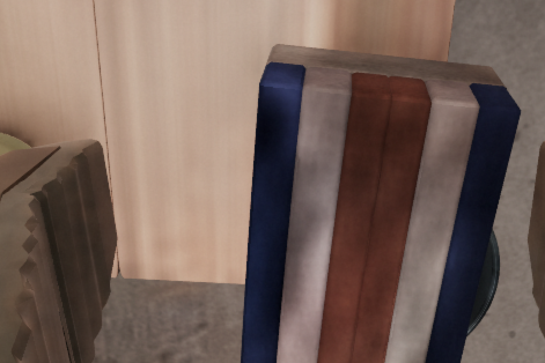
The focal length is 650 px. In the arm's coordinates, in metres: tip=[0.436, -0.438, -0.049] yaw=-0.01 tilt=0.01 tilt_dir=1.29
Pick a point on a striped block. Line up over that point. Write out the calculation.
Striped block: at (331, 237)
Where the gripper would land: (327, 131)
Gap right in the picture: about 0.000 m
Gap up in the picture: about -0.027 m
Picture right, in the arm's axes = (cos(yaw), sin(yaw)) = (cos(-0.01), sin(-0.01)) = (1.000, -0.010)
Picture up, in the arm's axes = (-sin(yaw), cos(yaw)) = (0.010, 1.000)
Move = gap right * picture right + gap up * picture up = 0.000 * (1.000, -0.010) + (-0.027) * (0.010, 1.000) = (0.000, -0.027) m
Goal = tip + move = (0.436, -0.438) + (0.000, -0.027) = (0.436, -0.465) m
Length of the move = sqrt(0.000^2 + (-0.027)^2) = 0.027 m
Lined up before the move (within 0.02 m)? 0.027 >= 0.02, so no
